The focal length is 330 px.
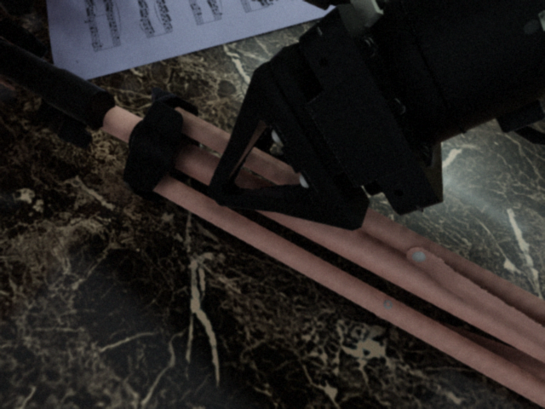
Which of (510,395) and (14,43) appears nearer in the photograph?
(510,395)

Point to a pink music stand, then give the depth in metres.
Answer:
(178, 152), 0.193 metres

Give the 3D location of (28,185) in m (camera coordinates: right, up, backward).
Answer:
(-0.184, 0.014, -0.246)

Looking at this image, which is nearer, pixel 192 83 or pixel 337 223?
pixel 337 223

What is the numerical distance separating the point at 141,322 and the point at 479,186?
255 millimetres

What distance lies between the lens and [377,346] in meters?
0.20

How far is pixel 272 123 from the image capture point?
11.6cm

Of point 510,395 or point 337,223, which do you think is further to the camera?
point 510,395

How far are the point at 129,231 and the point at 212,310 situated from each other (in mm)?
83

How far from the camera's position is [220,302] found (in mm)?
216

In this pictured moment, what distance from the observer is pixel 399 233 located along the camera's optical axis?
17.2 cm

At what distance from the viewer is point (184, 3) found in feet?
0.99

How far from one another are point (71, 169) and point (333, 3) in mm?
222

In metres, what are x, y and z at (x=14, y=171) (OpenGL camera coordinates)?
(-0.197, 0.025, -0.250)

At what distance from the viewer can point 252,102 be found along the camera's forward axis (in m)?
0.12

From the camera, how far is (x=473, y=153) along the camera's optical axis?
0.25 m

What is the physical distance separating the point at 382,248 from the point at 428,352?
0.270 ft

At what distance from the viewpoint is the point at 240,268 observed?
8.77 inches
